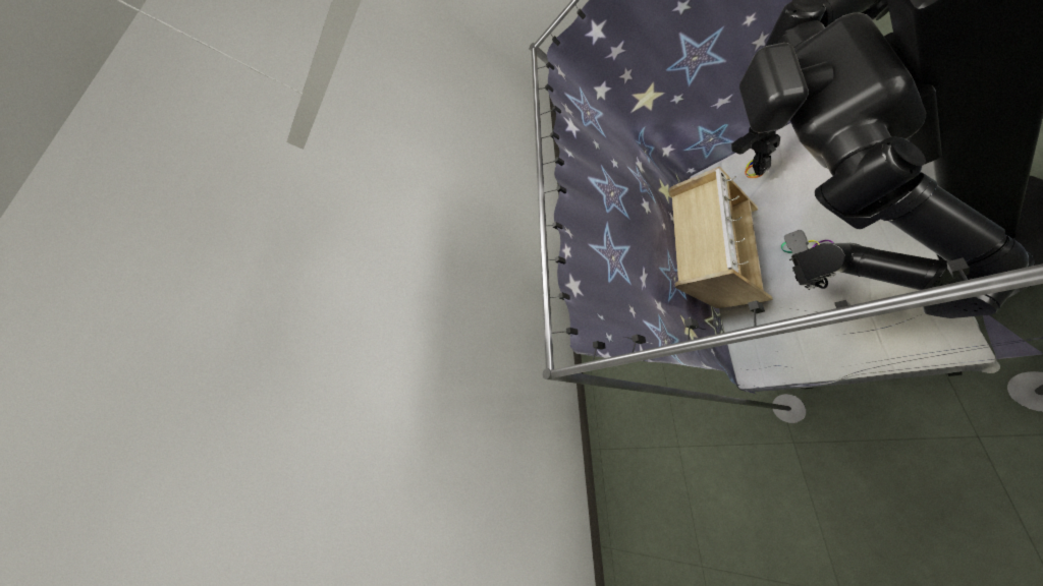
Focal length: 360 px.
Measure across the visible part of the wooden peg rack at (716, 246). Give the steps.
Actual span ≈ 52.4 cm
Edge pixels: (704, 173), (726, 307)
Span in pixels = √((726 − 704)² + (307 − 173)²) = 136 px
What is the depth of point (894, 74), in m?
0.65
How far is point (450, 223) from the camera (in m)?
2.50
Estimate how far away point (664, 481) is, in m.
2.20
